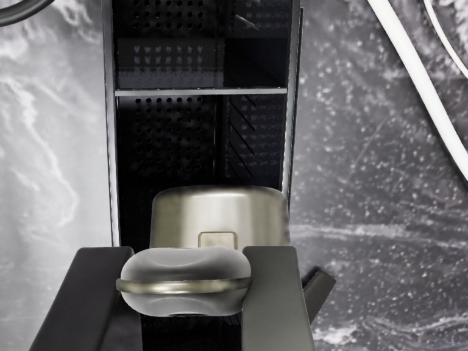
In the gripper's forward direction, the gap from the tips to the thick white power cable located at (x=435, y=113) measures 25.5 cm.
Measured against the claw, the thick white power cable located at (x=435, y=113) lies right.
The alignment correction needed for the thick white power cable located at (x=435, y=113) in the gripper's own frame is 11.3 cm right and 4.6 cm down.
